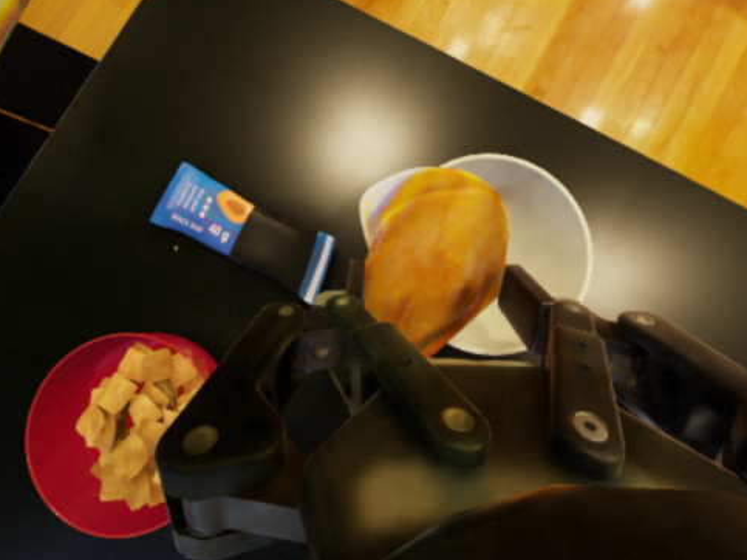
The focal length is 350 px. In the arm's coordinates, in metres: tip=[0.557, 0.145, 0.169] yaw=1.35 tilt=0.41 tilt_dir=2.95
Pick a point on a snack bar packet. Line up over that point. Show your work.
Snack bar packet: pixel (184, 212)
Where the gripper would land: (413, 272)
Offset right in the picture ≈ -0.166 m
Offset up in the picture ≈ 0.038 m
Picture right, in the arm's axes = (cos(yaw), sin(yaw)) = (cos(1.35), sin(1.35)) = (0.219, 0.976)
Picture up, in the arm's axes = (-sin(yaw), cos(yaw)) = (-0.976, 0.219)
Move = offset right × picture right + offset up × picture up = -0.166 × (0.219, 0.976) + 0.038 × (-0.976, 0.219) = (-0.073, -0.154) m
Target = tip + move = (0.557, 0.145) + (-0.073, -0.154) = (0.484, -0.009) m
Distance to move = √((-0.073)² + (-0.154)²) = 0.170 m
Lined up before moving (within 0.02 m)? 0.170 ≥ 0.02, so no
